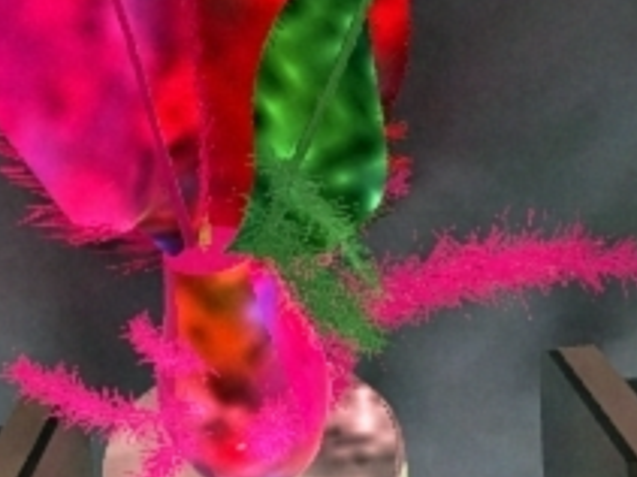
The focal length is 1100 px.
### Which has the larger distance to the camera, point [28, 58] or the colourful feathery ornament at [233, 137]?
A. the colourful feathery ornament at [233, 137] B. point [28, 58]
A

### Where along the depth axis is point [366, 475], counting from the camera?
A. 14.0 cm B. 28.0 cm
A

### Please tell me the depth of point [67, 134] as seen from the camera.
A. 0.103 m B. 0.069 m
A

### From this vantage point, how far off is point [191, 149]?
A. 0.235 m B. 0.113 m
B

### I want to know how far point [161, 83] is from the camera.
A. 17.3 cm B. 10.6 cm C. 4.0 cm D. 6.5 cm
B

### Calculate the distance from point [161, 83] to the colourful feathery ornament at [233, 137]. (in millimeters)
19 mm

